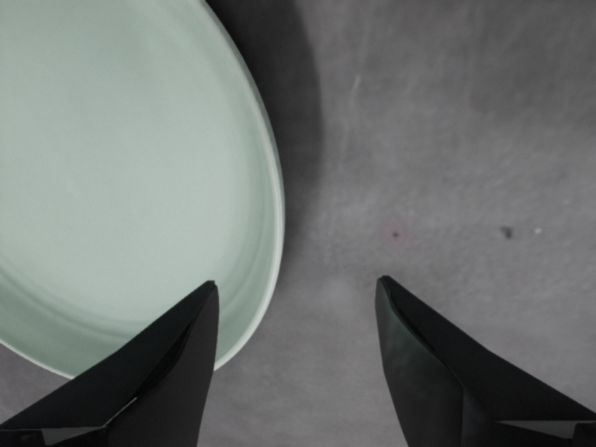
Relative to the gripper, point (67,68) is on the left.
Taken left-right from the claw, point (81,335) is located 104 mm left.
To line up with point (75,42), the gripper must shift left.
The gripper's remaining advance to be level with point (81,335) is 101 mm.
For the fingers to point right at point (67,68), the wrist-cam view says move up.
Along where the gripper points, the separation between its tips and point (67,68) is 99 mm.
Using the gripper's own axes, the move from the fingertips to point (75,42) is 80 mm left, 50 mm up and 97 mm forward.
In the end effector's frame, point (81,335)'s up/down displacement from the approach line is 86 mm down.
